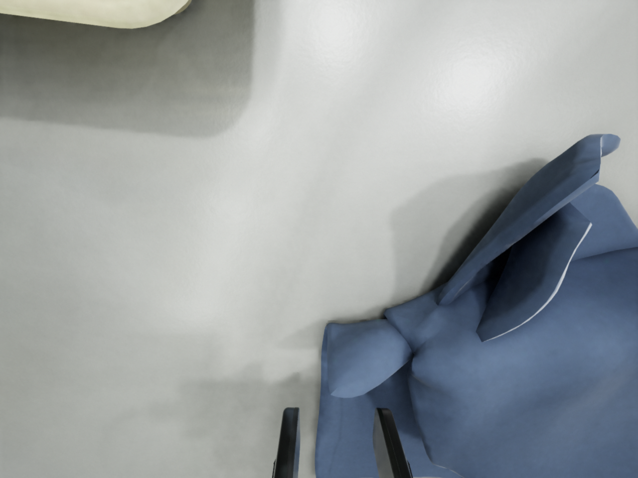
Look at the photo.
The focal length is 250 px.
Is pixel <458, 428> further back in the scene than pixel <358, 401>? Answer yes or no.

no

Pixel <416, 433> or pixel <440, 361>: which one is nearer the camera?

pixel <440, 361>

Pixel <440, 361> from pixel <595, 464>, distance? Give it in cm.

11.0

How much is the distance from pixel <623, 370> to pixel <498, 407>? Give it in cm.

4.7

